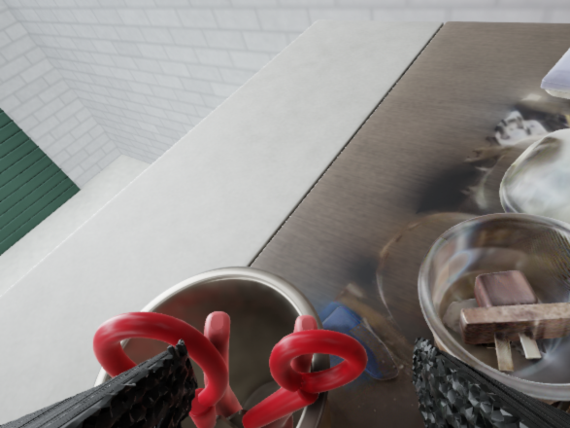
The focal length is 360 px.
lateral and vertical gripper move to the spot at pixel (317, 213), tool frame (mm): 10 right, 55 down
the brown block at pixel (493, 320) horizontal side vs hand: right
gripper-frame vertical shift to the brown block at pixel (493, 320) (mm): 63 down
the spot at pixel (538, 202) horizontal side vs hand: right
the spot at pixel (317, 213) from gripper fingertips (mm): 366
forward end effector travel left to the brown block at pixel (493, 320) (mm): 121
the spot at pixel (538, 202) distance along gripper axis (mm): 225
